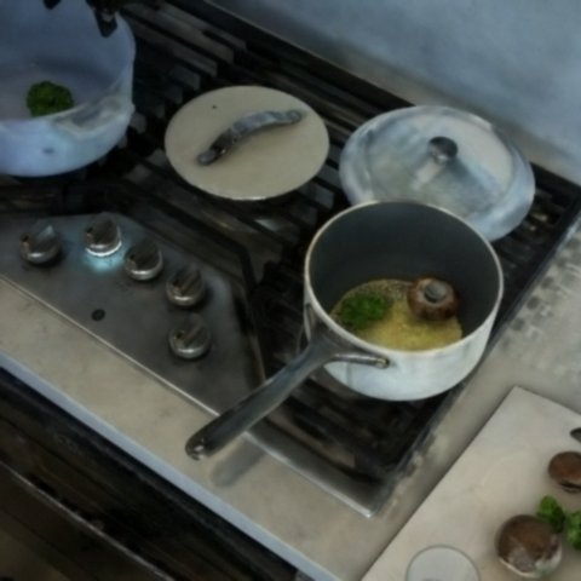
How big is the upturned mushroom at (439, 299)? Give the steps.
Physical size ≈ 5.9 cm
Endpoints: (406, 299), (461, 299)
Apparent size = 461 - 406 = 55 px
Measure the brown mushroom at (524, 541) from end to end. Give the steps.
Physical size ≈ 6.3 cm
Endpoints: (504, 521), (553, 570)
Apparent size = sqrt((553 - 504)^2 + (570 - 521)^2) = 69 px
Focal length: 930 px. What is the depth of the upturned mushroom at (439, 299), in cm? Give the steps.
Depth = focal length * physical size / apparent size = 930 * 5.9 / 55 = 99.8 cm
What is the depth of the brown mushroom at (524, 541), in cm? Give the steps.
Depth = focal length * physical size / apparent size = 930 * 6.3 / 69 = 84.9 cm
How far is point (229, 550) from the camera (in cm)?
103.9
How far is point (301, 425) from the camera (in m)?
1.009
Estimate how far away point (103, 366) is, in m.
1.010
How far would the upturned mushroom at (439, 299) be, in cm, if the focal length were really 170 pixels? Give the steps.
Depth = focal length * physical size / apparent size = 170 * 5.9 / 55 = 18.2 cm
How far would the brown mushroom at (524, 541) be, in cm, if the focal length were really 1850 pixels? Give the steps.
Depth = focal length * physical size / apparent size = 1850 * 6.3 / 69 = 168.9 cm
